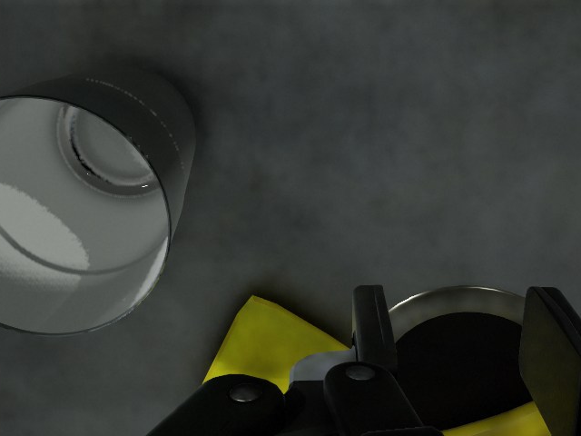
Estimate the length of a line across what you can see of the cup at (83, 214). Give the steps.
Actual size: about 7.8 cm
Edge pixels: (83, 70), (83, 333)
Apparent size = 333 - 70 = 263 px
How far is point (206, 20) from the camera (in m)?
0.275
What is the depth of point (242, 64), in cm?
28.0
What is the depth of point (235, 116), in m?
0.287
